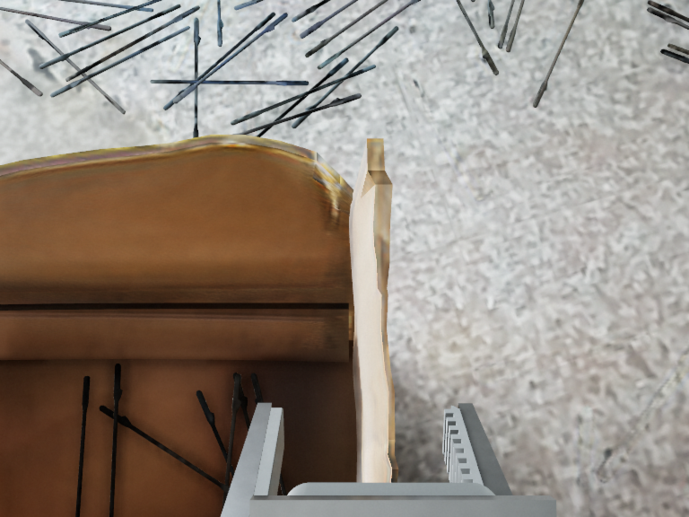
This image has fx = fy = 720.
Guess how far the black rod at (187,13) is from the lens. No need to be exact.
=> approximately 56 centimeters
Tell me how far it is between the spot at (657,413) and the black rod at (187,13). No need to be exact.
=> approximately 45 centimeters
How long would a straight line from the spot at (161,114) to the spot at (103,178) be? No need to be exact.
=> approximately 29 centimeters
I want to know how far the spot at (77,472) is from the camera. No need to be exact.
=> approximately 46 centimeters
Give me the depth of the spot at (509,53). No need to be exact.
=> approximately 56 centimeters
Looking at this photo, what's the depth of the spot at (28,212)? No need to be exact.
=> approximately 28 centimeters
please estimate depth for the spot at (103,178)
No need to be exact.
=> approximately 26 centimeters
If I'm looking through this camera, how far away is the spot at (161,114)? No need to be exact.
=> approximately 54 centimeters
